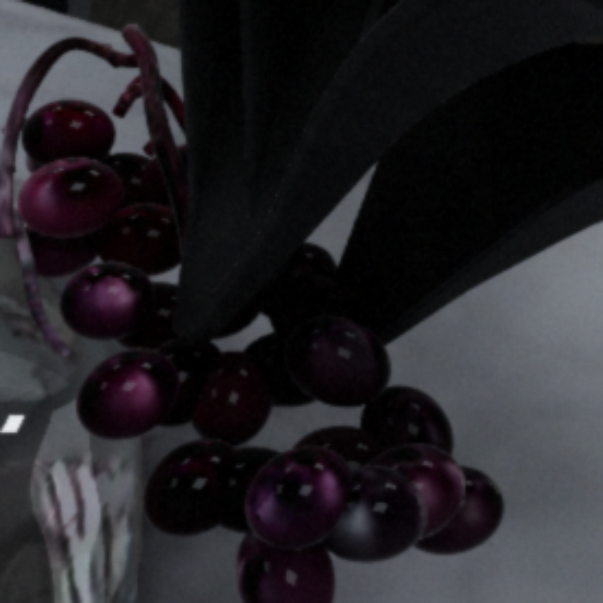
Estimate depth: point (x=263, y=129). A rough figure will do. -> Around 0.19 m.
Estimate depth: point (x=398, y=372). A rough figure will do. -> Around 0.35 m.
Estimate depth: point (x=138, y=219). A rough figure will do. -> Around 0.25 m.
